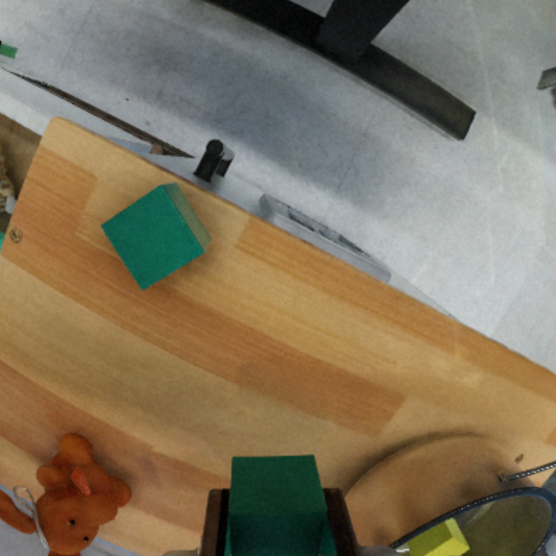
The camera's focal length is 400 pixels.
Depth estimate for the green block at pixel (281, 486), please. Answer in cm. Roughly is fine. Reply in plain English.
The range from the camera to the green block at pixel (281, 486) is 12 centimeters.

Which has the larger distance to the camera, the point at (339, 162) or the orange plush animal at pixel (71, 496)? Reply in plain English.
Measured from the camera, the farther of the point at (339, 162) and the orange plush animal at pixel (71, 496) is the point at (339, 162).

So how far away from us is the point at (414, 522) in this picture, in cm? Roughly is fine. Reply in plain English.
The distance between the lens and the point at (414, 522) is 16 centimeters.

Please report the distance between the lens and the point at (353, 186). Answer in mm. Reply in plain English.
Looking through the camera, the point at (353, 186) is about 735 millimeters away.

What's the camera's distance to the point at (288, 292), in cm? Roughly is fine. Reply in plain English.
The point at (288, 292) sits 18 centimeters from the camera.

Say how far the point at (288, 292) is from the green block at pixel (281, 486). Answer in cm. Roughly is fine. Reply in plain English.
The direct distance between the point at (288, 292) and the green block at pixel (281, 486) works out to 9 centimeters.

